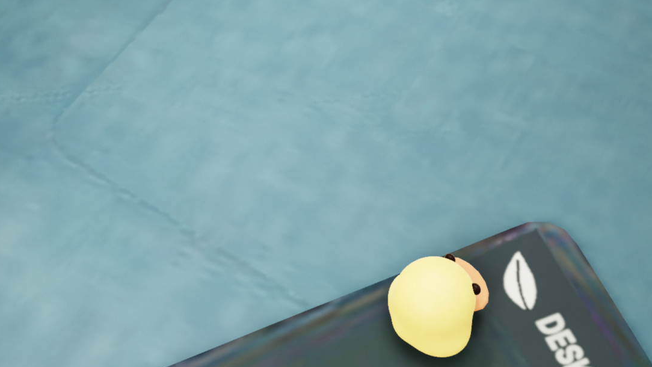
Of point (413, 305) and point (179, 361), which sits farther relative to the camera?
point (179, 361)

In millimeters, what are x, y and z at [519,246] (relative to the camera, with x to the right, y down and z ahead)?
(77, 25, 343)

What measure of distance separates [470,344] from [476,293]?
2.7 centimetres

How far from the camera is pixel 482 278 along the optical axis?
1.046ft

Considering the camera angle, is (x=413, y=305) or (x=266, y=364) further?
(x=266, y=364)

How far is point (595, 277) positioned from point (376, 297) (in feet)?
0.280

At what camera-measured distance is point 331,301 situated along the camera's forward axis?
33.8cm

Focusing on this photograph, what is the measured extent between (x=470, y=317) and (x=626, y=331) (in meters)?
0.063

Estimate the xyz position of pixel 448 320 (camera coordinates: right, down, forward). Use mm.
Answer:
(43, 48, 300)

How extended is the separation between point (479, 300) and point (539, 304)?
0.101ft

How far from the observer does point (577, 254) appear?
1.113ft

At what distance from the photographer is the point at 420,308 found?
30.0 cm

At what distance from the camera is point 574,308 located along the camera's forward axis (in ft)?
1.076

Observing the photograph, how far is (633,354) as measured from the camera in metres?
0.317

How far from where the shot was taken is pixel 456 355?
32.2cm

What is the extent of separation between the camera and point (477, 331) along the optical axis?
0.326 metres
